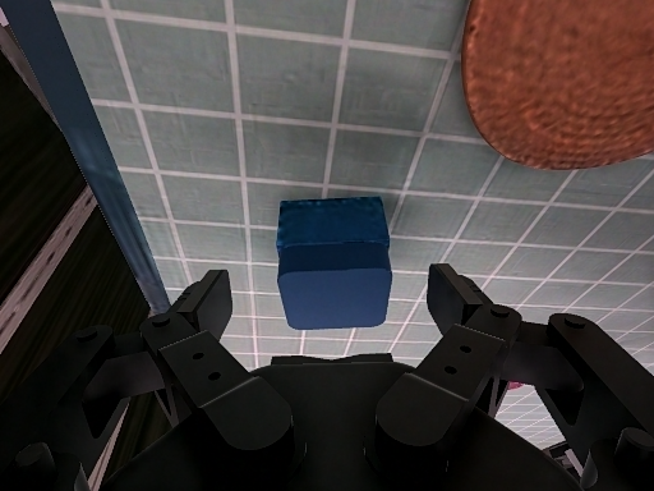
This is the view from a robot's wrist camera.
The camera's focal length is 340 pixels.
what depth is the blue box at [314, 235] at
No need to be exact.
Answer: about 19 centimetres
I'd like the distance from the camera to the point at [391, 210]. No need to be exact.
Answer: about 22 centimetres
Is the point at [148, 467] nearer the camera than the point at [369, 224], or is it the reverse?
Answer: the point at [148, 467]
